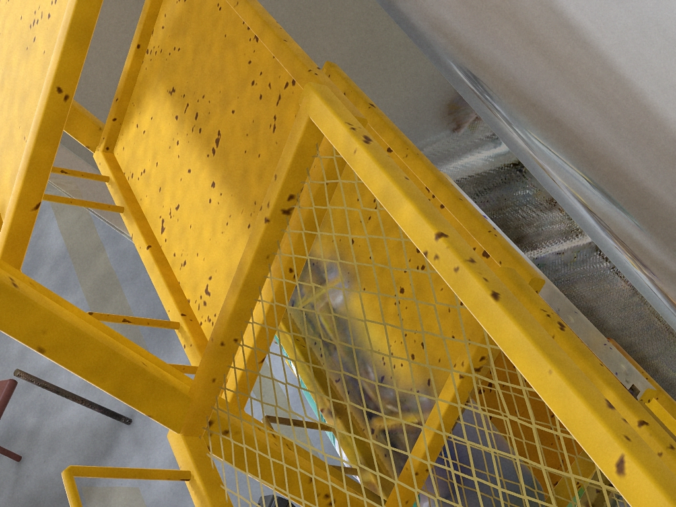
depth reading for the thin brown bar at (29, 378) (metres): 2.197
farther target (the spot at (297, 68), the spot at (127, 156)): spot at (127, 156)
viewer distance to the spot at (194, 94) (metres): 0.708
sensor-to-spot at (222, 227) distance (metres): 0.647
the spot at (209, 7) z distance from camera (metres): 0.706
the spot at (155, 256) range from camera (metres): 0.709
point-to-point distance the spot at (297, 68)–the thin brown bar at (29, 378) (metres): 1.752
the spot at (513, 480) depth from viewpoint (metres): 0.723
